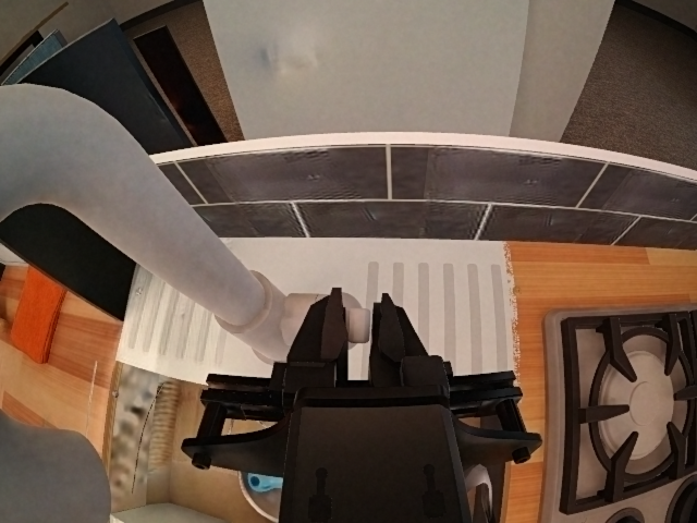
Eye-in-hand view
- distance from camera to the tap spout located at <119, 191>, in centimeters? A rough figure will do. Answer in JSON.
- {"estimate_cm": 7}
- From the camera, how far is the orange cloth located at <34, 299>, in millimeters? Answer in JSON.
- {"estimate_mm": 262}
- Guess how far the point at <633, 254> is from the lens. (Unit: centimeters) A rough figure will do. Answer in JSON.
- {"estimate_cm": 21}
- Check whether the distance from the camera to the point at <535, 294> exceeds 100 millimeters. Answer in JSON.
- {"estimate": true}
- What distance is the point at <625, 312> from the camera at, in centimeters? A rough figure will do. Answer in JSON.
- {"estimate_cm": 18}
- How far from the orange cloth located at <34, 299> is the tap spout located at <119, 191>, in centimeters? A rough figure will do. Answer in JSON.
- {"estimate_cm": 38}
